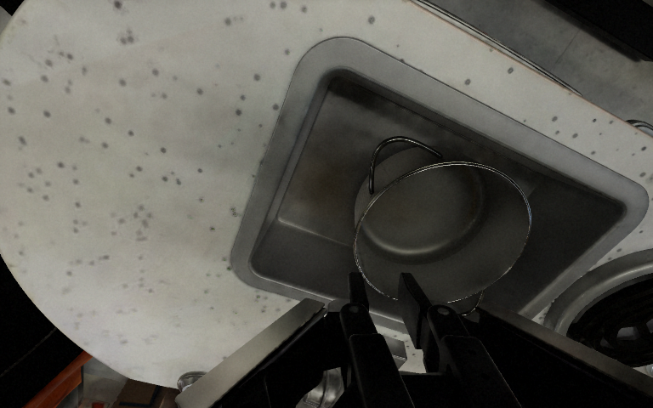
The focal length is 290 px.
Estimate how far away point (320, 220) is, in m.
0.278
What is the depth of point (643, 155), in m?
0.178
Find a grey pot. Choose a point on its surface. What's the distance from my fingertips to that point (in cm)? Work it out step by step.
Where the fingertips would meet: at (379, 287), depth ≈ 16.4 cm
Grey pot: at (470, 216), depth ≈ 27.2 cm
Forward = object depth - fingertip depth = 27.2 - 16.4 = 10.8 cm
Right of the fingertips ≈ 10.6 cm
Down from the fingertips ≈ -3.6 cm
Total distance = sqrt(forward^2 + right^2 + down^2) = sqrt(10.8^2 + 10.6^2 + (-3.6)^2) = 15.6 cm
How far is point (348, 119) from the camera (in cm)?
23.2
